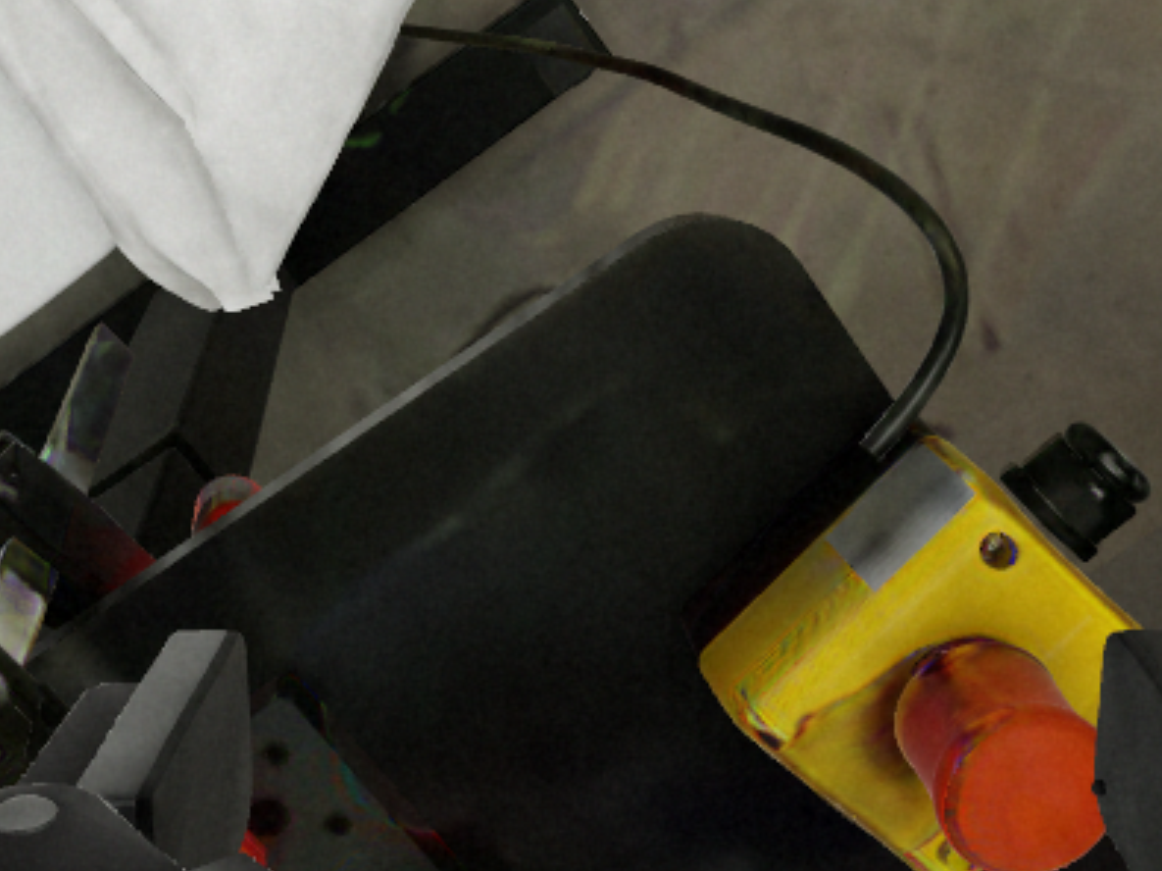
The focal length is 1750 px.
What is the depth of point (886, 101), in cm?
126.4
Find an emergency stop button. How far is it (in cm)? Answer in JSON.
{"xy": [869, 631], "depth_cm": 38.3}
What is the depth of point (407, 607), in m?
0.435
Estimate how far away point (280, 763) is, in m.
0.433
